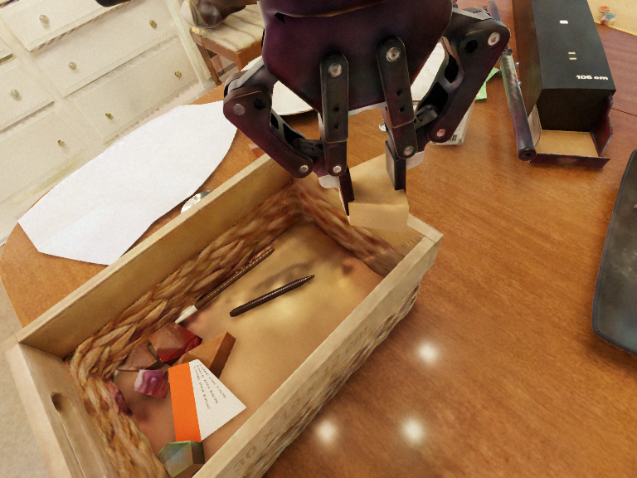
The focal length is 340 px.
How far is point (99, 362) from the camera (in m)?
0.329
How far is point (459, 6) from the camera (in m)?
0.719
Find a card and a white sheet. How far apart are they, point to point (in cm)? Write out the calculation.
Card: pixel (194, 400), depth ≈ 30.6 cm
White sheet: pixel (86, 201), depth ≈ 51.1 cm
Gap across the image ≈ 31.3 cm
Depth gap = 51.1 - 30.6 = 20.5 cm
Distance = √(gap across the image² + depth gap²) = √(31.3² + 20.5²) = 37.4 cm
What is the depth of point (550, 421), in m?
0.287
